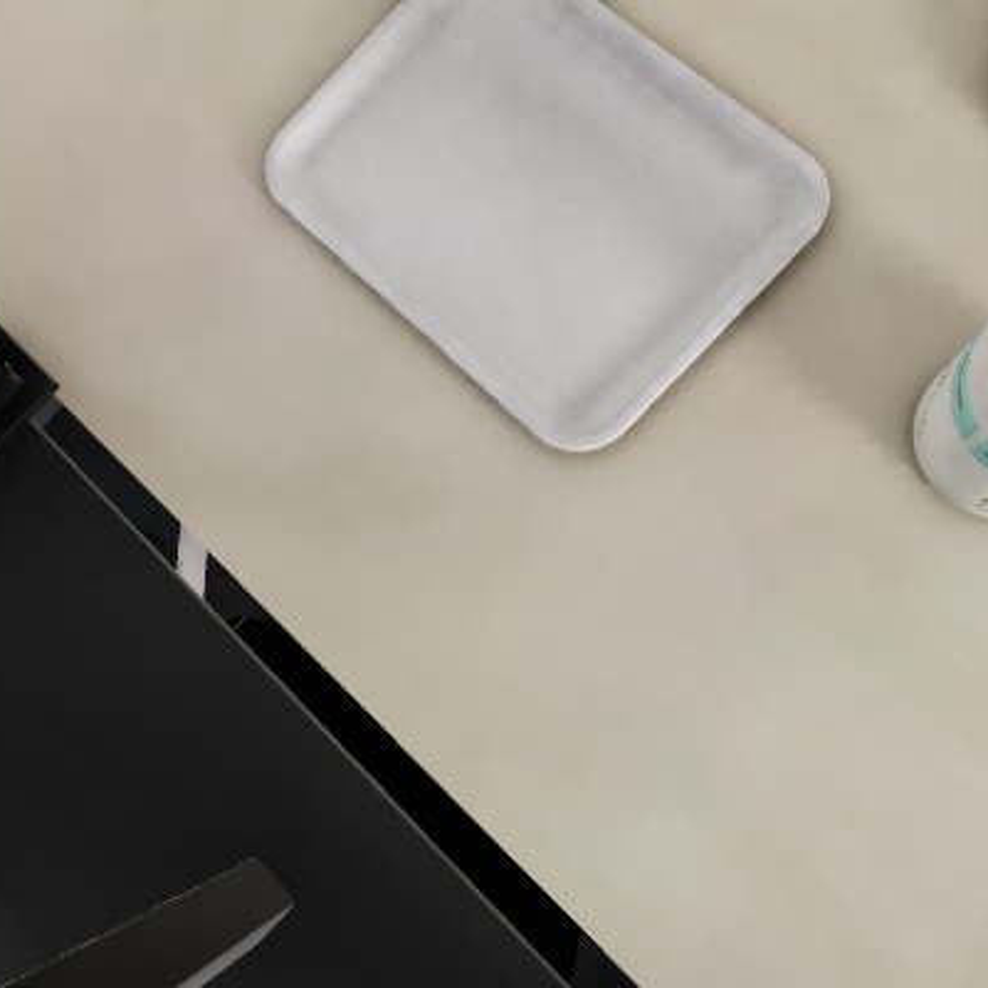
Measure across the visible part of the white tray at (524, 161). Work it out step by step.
Real size ≈ 19.7 cm
Opposite edges: (416, 328), (665, 52)
Apparent size = √((665 - 416)² + (328 - 52)²) = 372 px
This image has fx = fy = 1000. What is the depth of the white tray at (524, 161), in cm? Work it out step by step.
Distance from the camera = focal length × real size / apparent size = 1000 × 19.7 / 372 = 53.0 cm
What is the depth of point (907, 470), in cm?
48.2
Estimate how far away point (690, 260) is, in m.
0.519
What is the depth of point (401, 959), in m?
0.465
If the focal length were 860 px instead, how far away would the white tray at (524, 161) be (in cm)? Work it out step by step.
Distance from the camera = focal length × real size / apparent size = 860 × 19.7 / 372 = 45.5 cm
